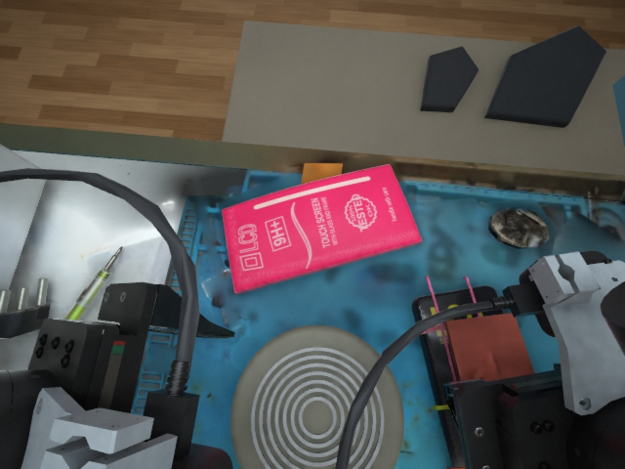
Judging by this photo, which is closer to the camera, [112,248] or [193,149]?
[112,248]

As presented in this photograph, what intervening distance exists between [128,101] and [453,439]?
4.962ft

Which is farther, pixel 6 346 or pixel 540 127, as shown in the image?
pixel 540 127

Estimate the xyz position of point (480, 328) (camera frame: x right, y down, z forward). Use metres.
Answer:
(0.144, 0.080, 0.281)

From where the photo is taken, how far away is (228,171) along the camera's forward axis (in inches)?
13.58

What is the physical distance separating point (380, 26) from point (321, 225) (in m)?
1.454

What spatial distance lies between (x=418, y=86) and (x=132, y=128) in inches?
41.76

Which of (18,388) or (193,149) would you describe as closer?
(18,388)

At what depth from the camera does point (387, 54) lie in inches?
34.54

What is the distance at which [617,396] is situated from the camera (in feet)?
0.519

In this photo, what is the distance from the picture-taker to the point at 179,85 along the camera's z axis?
1332mm

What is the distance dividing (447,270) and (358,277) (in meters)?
0.086

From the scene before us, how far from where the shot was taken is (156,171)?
1.130 ft

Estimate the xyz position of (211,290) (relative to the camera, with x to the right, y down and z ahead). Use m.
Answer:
(-0.095, 0.053, 0.309)

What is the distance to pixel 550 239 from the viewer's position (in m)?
0.325

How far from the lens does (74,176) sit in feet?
0.464

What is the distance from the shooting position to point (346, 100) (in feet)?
2.745
